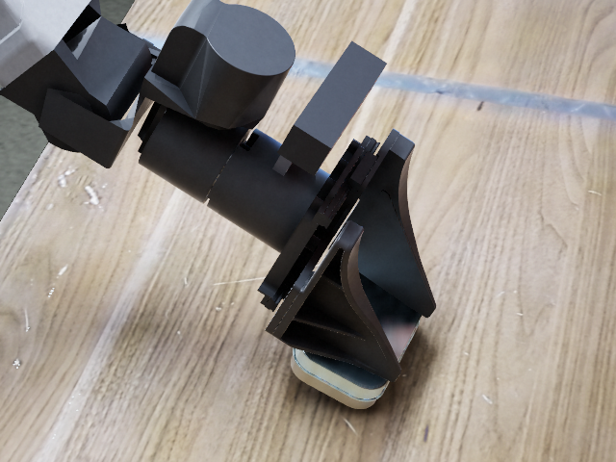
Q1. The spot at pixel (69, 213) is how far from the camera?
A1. About 4.3 feet from the camera.

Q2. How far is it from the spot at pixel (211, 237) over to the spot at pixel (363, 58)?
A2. ~0.8 feet

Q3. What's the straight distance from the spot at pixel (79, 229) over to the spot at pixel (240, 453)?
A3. I'd say 0.8 feet.

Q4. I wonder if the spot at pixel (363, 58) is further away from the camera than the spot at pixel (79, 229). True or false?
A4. false

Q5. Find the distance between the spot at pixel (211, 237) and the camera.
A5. 4.3 feet, roughly.

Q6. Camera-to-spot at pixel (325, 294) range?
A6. Somewhere near 3.7 feet.

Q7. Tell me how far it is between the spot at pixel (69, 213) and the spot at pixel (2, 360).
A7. Estimated: 0.5 feet.

